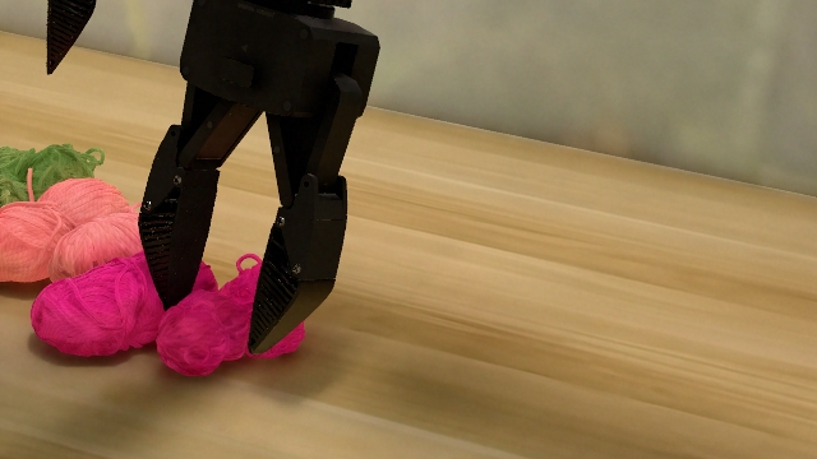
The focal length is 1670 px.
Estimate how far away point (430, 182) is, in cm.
110.2
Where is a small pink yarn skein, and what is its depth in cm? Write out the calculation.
Pixel: (198, 348)
Edges: (191, 376), (212, 292)
Apparent size = √((212 − 191)² + (376 − 292)²) = 87 px
Actual size ≈ 4.4 cm
Distance = focal length × actual size / apparent size = 1670 × 4.4 / 87 = 84.5 cm
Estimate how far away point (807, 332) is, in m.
0.939
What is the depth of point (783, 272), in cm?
101.1
